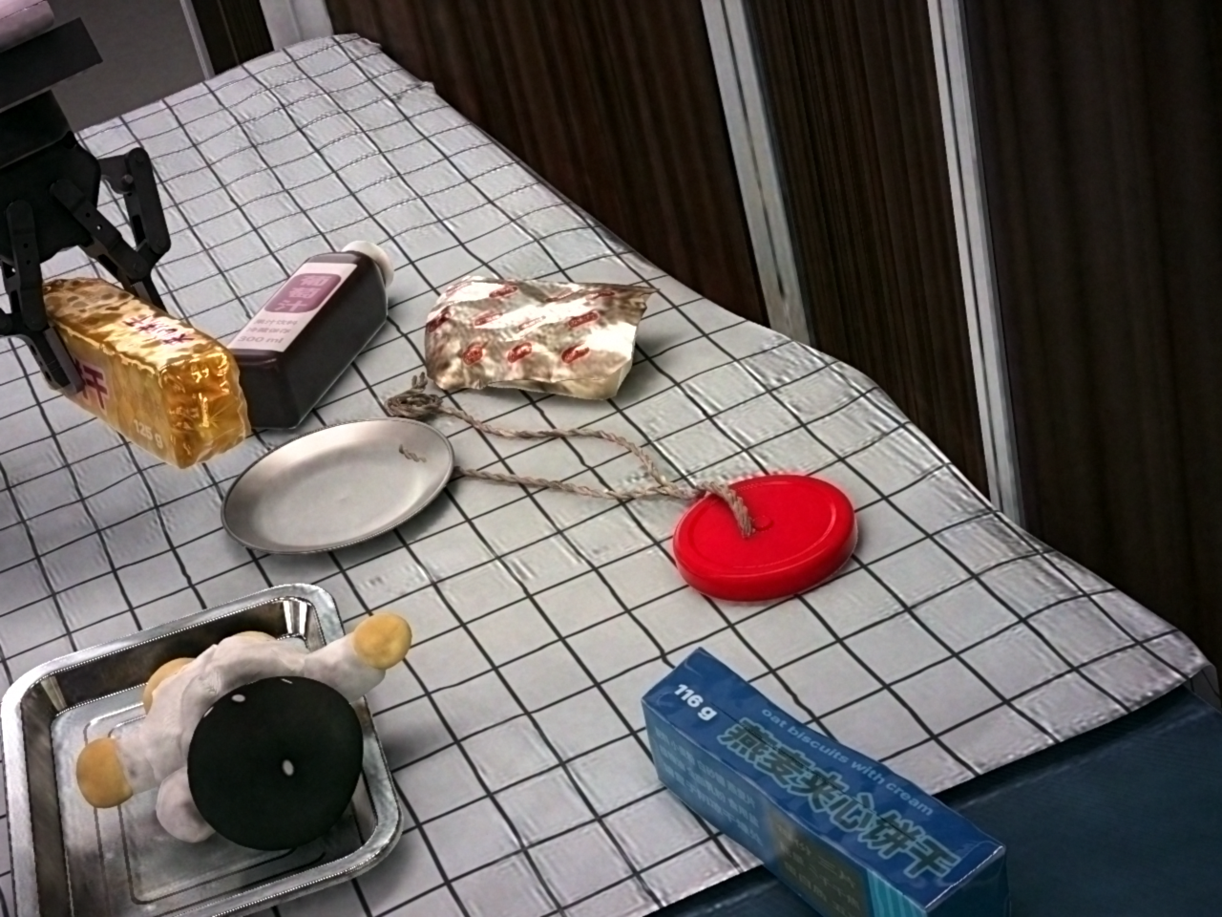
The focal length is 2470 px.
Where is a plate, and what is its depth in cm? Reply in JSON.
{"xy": [335, 501], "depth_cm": 138.4}
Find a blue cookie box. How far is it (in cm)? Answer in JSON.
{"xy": [876, 867], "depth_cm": 96.5}
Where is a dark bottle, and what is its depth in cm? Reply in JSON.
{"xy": [299, 351], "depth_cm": 146.0}
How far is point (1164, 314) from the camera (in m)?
1.14
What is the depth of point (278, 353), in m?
1.45
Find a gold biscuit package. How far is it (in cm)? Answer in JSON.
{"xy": [168, 366], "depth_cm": 124.3}
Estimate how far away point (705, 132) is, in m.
1.74
